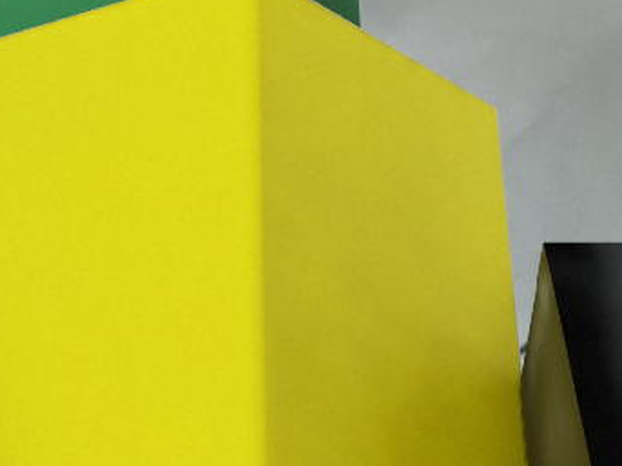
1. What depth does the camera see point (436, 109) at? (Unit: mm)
Point (436, 109) sits 111 millimeters from the camera.
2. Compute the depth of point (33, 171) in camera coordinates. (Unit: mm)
The camera is separated from point (33, 171) by 101 millimeters.
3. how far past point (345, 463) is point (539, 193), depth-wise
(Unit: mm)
Measured from the camera, point (539, 193) sits behind point (345, 463) by 178 millimeters.
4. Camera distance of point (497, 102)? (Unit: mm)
From the look of it, point (497, 102) is 269 millimeters from the camera.
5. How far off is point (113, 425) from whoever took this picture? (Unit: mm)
The distance between the lens and point (113, 425) is 91 millimeters.
